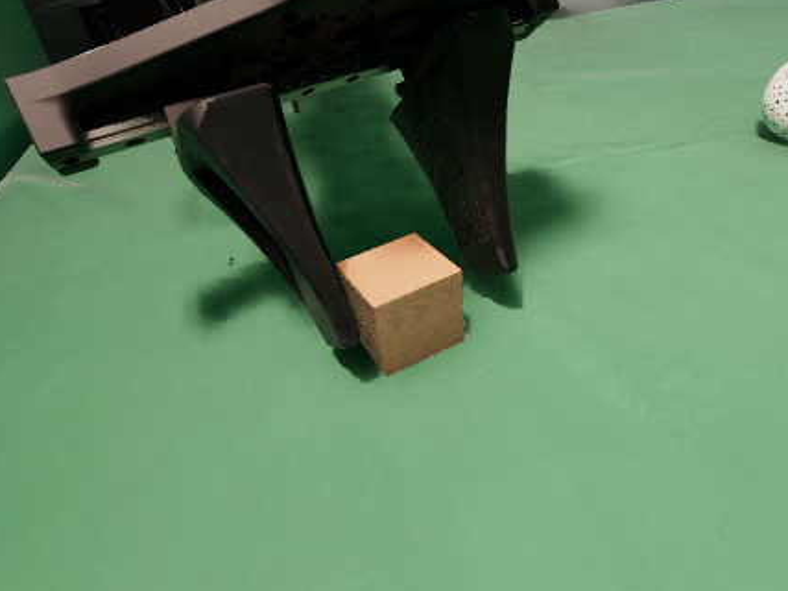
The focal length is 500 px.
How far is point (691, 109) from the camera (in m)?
0.289
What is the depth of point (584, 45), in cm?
42.5
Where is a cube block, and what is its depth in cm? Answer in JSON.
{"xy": [427, 298], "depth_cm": 15.2}
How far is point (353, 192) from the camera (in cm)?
27.5
